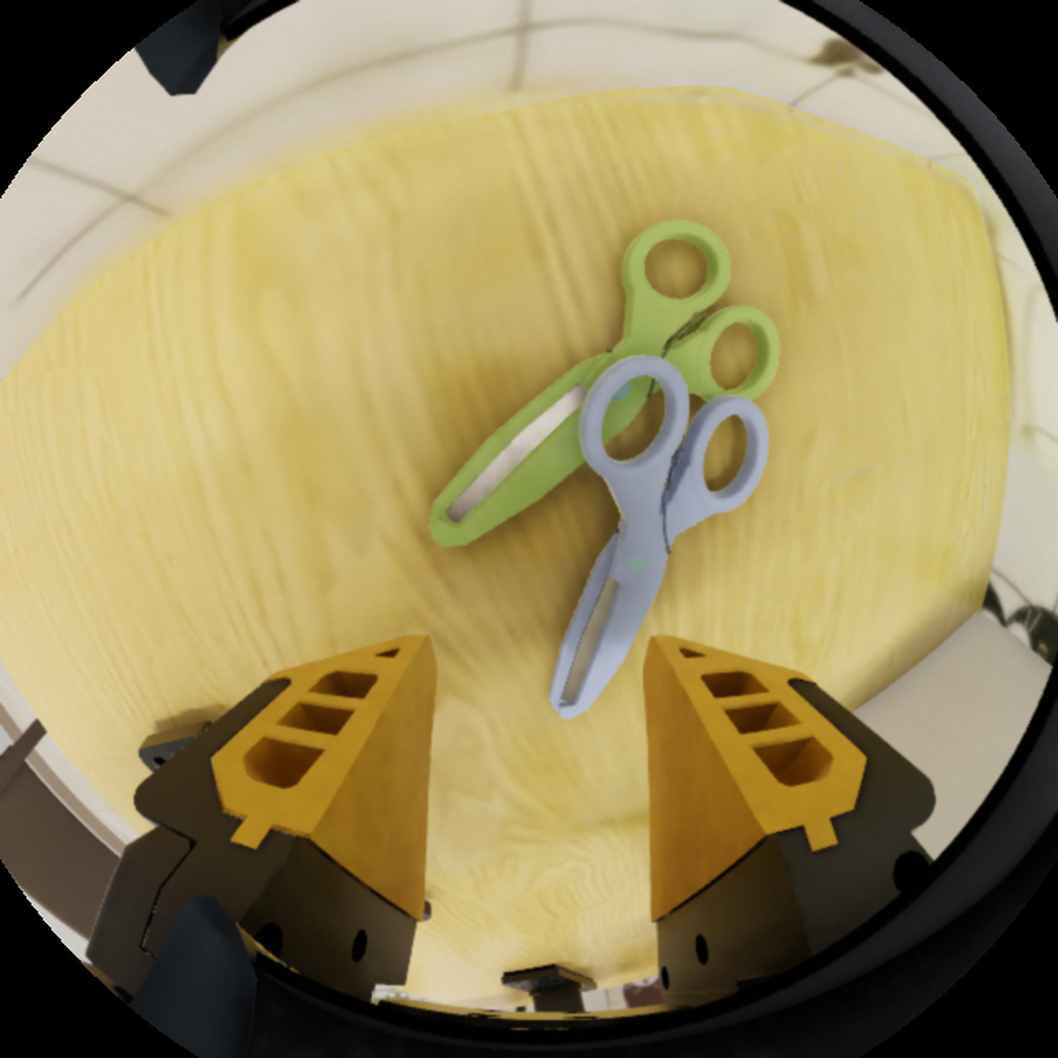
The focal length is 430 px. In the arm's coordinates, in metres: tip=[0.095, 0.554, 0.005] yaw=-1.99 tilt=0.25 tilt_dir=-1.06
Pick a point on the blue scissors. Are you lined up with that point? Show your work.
Blue scissors: at (582, 658)
Going straight down, the gripper lands at: (519, 568)
Offset right in the image ≈ 0.021 m
Offset up in the image ≈ -0.033 m
Image right, in the arm's axes = (cos(yaw), sin(yaw)) = (cos(-1.99), sin(-1.99)) = (-0.407, -0.913)
Image up, in the arm's axes = (-sin(yaw), cos(yaw)) = (0.913, -0.407)
Move = offset right × image right + offset up × image up = 0.021 × (-0.407, -0.913) + (-0.033) × (0.913, -0.407) = (-0.039, -0.006) m
New position = tip + move = (0.095, 0.554) + (-0.039, -0.006) = (0.056, 0.548) m
Distance to move = √((-0.039)² + (-0.006)²) = 0.039 m
Lined up (within 0.02 m)? 0.039 ≥ 0.02, so no
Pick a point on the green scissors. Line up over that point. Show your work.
Green scissors: at (531, 457)
Going straight down, the gripper lands at: (519, 568)
Offset right in the image ≈ 0.003 m
Offset up in the image ≈ 0.037 m
Image right, in the arm's axes = (cos(yaw), sin(yaw)) = (cos(-1.99), sin(-1.99)) = (-0.407, -0.913)
Image up, in the arm's axes = (-sin(yaw), cos(yaw)) = (0.913, -0.407)
Move = offset right × image right + offset up × image up = 0.003 × (-0.407, -0.913) + 0.037 × (0.913, -0.407) = (0.033, -0.018) m
New position = tip + move = (0.095, 0.554) + (0.033, -0.018) = (0.128, 0.536) m
Distance to move = √(0.033² + (-0.018)²) = 0.038 m
Lined up before the move (within 0.02 m)? 0.038 ≥ 0.02, so no
